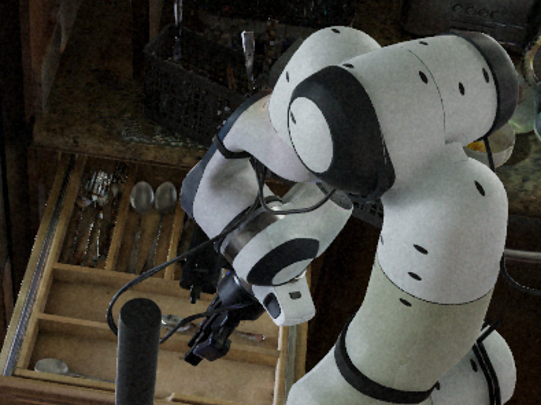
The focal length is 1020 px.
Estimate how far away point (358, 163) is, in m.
0.846
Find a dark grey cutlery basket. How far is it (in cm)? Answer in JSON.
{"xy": [165, 121], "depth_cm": 170.7}
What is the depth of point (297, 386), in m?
1.015
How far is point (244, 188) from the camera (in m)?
1.240
